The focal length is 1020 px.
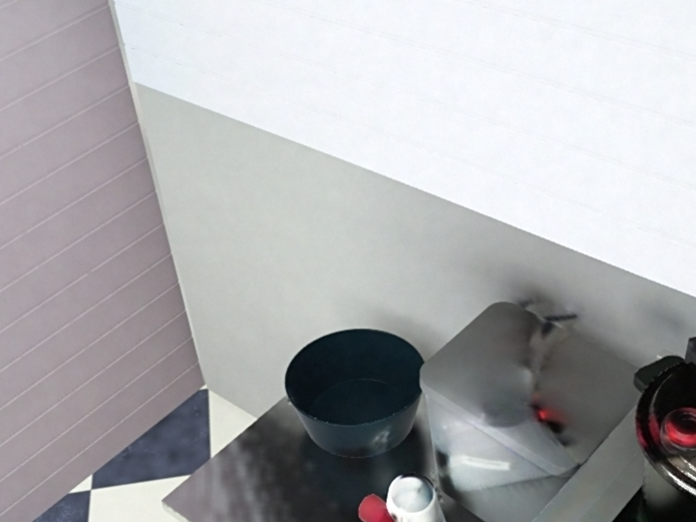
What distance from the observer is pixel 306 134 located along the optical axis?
2.058 m

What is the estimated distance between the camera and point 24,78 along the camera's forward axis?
2.209 meters

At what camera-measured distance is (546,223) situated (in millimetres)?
1746

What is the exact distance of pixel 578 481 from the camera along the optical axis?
1497 mm

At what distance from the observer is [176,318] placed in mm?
2840

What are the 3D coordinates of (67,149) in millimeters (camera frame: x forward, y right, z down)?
(2360, -652, -259)

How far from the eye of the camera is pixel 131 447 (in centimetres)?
285.6

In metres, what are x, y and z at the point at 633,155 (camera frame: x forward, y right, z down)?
(1.562, 0.421, -0.154)

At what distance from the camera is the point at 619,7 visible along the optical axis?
1460 millimetres

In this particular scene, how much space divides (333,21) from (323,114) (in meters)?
0.203

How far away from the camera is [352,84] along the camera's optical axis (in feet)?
6.221

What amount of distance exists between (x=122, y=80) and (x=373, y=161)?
777mm

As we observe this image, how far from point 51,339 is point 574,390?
139.5cm

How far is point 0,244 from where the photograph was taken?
2301 millimetres

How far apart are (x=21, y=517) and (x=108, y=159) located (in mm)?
985

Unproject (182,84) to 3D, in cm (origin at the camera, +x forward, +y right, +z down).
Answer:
(225.6, -36.6, -38.6)
